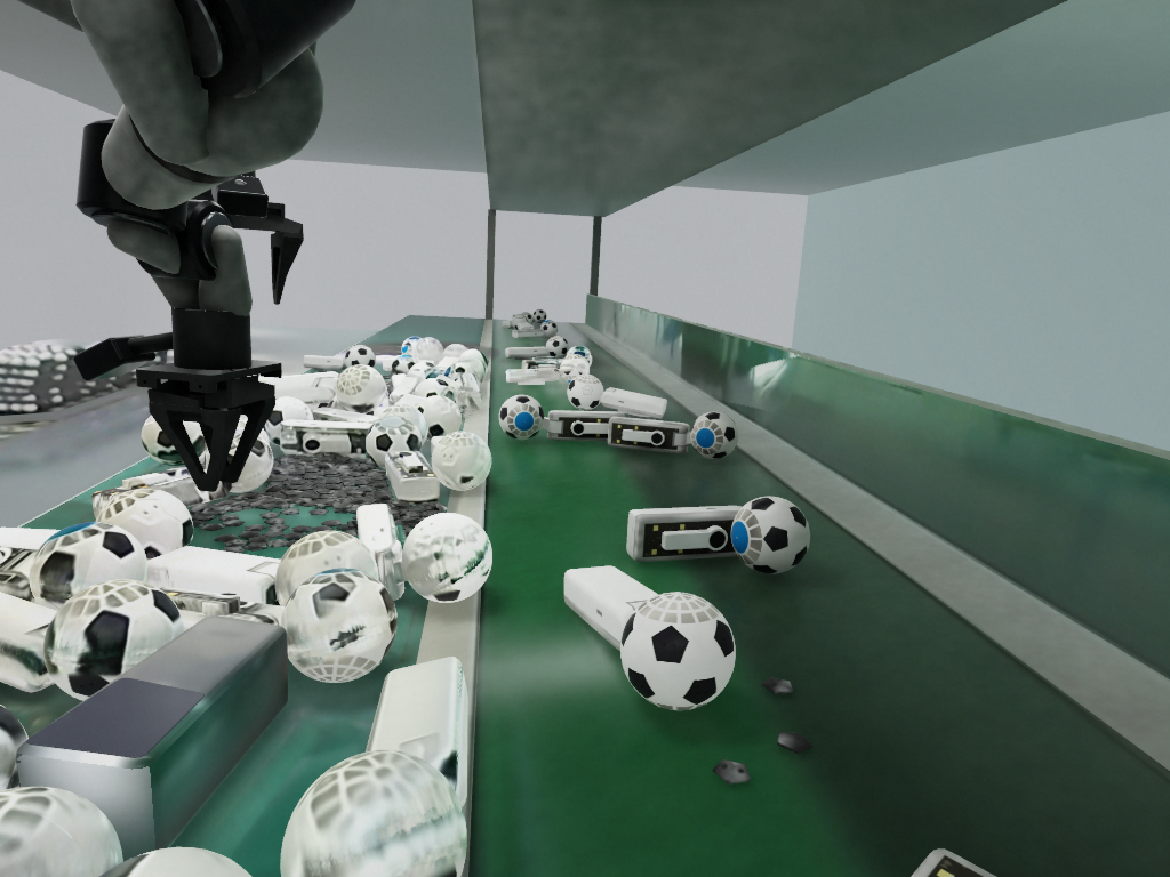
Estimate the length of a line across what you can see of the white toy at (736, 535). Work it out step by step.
True size ≈ 14.8 cm
Endpoints: (627, 535), (810, 535)
Apparent size = 810 − 627 = 183 px
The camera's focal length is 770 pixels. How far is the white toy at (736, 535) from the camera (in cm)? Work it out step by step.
Distance from the camera = focal length × true size / apparent size = 770 × 14.8 / 183 = 62.3 cm
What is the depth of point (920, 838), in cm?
34.0
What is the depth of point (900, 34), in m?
0.811
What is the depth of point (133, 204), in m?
0.491
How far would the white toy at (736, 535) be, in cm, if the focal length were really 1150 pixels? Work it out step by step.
Distance from the camera = focal length × true size / apparent size = 1150 × 14.8 / 183 = 93.0 cm
